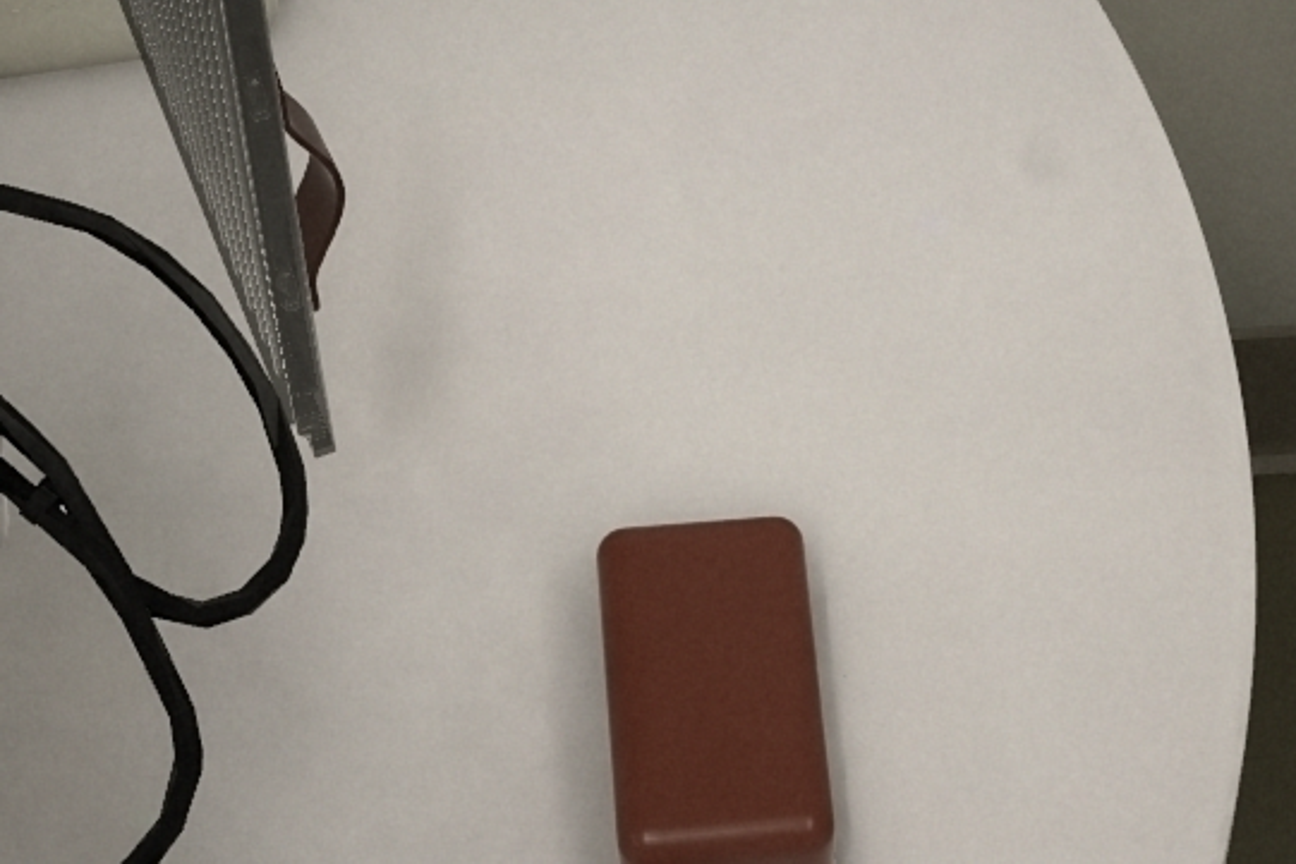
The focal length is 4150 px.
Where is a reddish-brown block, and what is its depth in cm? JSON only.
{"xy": [741, 788], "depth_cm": 103.7}
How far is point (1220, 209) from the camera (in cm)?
187.3
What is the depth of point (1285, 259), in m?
1.908
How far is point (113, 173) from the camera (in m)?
1.201
